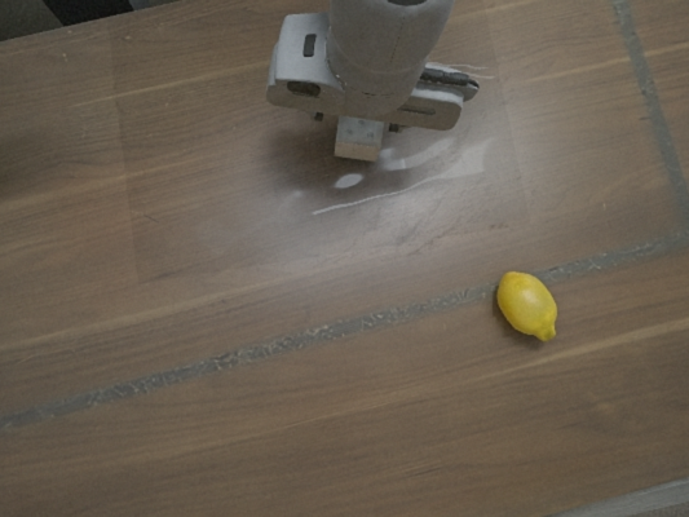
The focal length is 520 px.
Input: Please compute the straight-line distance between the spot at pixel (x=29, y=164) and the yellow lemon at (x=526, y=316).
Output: ~634 mm
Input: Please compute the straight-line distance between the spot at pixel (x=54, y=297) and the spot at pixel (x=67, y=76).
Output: ~286 mm
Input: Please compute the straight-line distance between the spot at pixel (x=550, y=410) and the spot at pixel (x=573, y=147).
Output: ~329 mm
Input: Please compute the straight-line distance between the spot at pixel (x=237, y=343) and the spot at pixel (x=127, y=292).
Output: ~150 mm
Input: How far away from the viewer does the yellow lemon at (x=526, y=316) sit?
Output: ~596 mm
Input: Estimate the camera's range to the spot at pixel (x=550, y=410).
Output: ~638 mm
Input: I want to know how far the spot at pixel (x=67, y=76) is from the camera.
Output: ~656 mm
